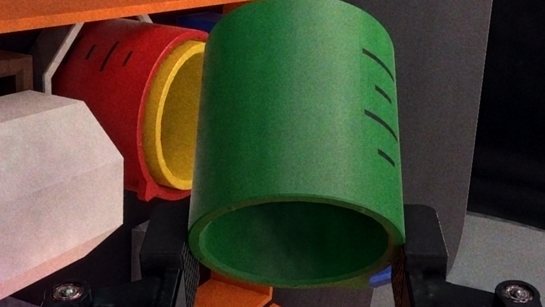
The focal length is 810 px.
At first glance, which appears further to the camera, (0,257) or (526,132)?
(526,132)

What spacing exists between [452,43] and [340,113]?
2.028ft

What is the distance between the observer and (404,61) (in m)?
0.62

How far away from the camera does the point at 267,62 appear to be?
0.15 m

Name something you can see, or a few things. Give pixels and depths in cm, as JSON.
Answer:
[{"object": "green beaker", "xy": [300, 106], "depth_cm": 14.1}]

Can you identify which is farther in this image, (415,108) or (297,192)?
(415,108)

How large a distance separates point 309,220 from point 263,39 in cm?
4.1

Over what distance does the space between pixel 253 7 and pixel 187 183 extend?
0.388 feet

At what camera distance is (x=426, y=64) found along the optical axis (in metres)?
0.67

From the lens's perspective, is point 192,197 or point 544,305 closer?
point 192,197

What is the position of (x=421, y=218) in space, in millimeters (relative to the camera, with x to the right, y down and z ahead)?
(28, 12, 154)

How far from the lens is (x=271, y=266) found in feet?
0.54

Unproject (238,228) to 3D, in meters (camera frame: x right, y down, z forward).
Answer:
(-0.007, 0.015, 0.165)

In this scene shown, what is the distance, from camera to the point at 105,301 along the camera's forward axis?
138mm

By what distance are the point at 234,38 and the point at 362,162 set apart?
36mm

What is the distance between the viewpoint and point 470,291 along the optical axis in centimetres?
13.8

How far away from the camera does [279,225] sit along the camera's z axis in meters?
0.17

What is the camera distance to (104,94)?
0.25 metres
